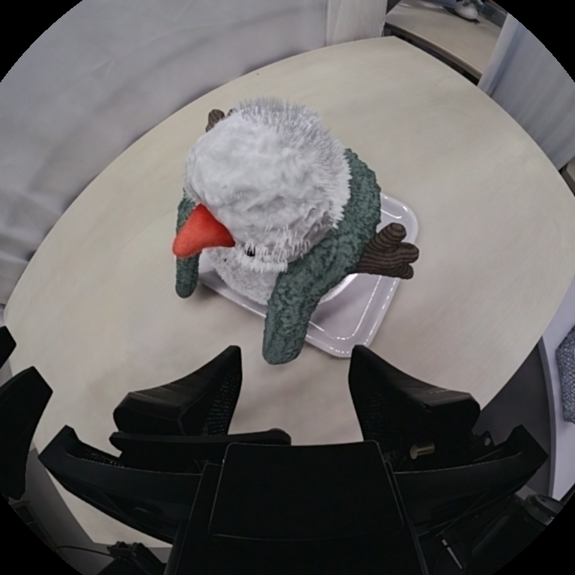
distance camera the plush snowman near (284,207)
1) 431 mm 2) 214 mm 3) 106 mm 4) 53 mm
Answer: 3) 106 mm
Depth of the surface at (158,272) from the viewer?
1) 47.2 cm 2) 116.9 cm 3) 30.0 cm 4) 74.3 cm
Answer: 3) 30.0 cm
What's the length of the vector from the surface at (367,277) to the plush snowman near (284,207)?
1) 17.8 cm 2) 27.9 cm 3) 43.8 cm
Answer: 1) 17.8 cm
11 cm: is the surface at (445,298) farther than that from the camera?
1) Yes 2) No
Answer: 1) Yes
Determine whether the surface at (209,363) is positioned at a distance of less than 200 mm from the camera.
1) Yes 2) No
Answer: 1) Yes
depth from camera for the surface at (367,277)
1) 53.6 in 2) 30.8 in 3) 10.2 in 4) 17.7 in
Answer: 3) 10.2 in
